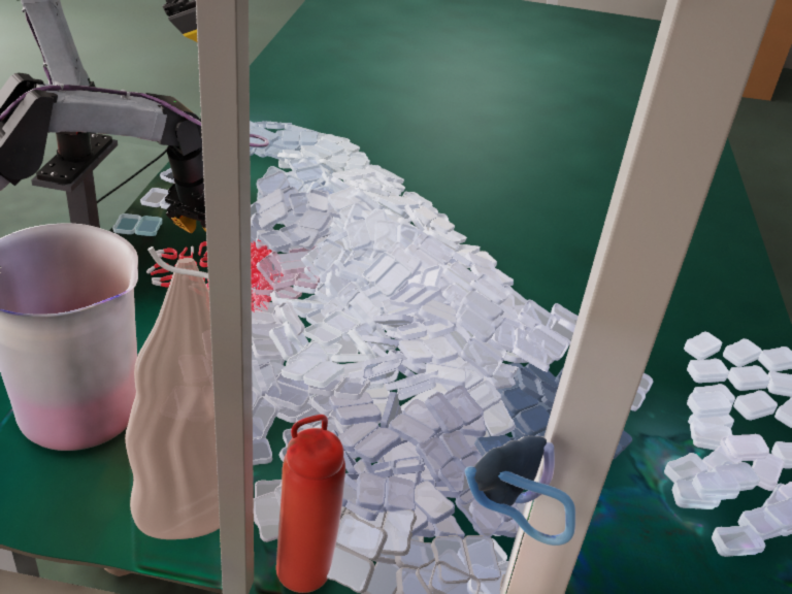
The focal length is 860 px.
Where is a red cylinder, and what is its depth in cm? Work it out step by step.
Pixel: (308, 484)
Edge pixels: (280, 501), (342, 505)
Size in the image = √((342 - 280)² + (505 - 501)²) = 62 px
Real size ≈ 6.7 cm
Distance from the camera = focal length × real size / size in the image = 860 × 6.7 / 62 = 92.9 cm
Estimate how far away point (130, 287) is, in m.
1.026
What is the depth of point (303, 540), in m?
0.939
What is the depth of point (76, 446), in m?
1.126
